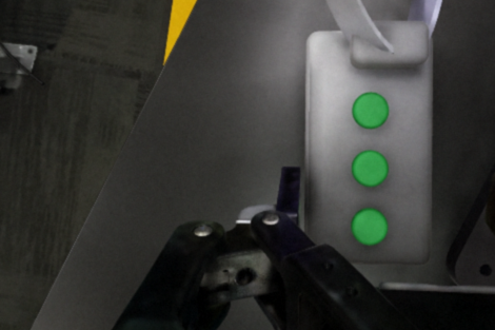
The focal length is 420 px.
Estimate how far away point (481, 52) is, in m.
0.20
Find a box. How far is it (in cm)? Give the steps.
Location: (355, 98)
Edge pixels: (305, 94), (432, 100)
Size in the image = √((432 − 305)² + (100 − 94)²) = 127 px
Physical size ≈ 4.9 cm
Distance from the camera = focal length × physical size ÷ size in the image = 420 × 4.9 ÷ 127 = 16.2 cm
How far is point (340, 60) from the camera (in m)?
0.16
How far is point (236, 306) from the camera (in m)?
0.20
